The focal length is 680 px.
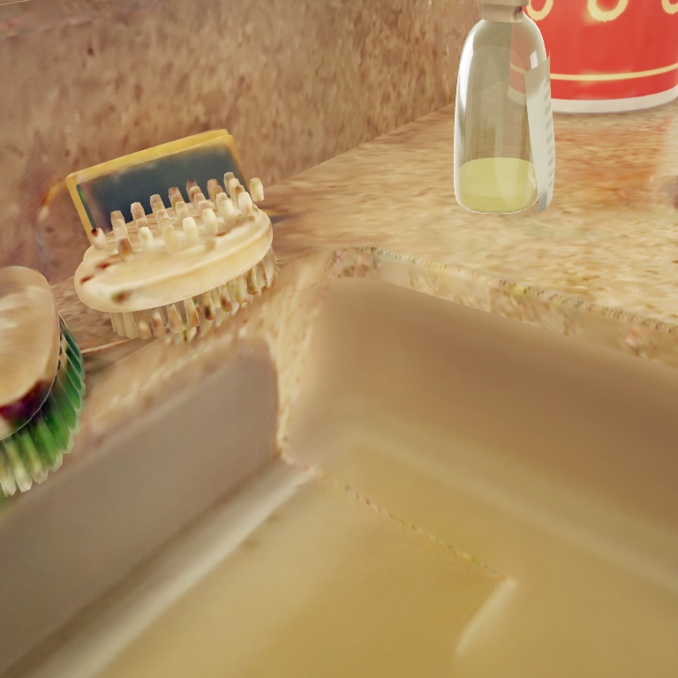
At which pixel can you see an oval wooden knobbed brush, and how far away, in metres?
[171,252], 0.308 metres

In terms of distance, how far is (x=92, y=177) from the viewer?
0.358m

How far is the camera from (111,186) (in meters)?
0.362

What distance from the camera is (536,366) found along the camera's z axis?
35.2cm

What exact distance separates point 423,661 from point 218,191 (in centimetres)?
24.4

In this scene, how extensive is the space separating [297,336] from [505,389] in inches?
4.91

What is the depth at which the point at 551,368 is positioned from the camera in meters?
0.347

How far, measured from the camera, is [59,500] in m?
0.305

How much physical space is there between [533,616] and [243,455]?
0.177 meters

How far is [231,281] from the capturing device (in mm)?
345

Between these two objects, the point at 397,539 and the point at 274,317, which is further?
the point at 274,317

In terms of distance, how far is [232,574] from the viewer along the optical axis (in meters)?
0.344

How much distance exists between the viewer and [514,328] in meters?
0.351

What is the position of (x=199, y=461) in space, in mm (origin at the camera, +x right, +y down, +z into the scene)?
(-76, 66, 367)

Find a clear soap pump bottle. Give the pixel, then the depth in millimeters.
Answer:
[510,178], 391 millimeters

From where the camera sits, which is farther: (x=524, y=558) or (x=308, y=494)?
(x=308, y=494)

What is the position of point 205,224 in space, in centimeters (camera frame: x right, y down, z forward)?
(-6.4, -5.4, 32.1)

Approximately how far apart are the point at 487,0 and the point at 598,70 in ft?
0.813

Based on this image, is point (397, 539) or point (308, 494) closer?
point (397, 539)
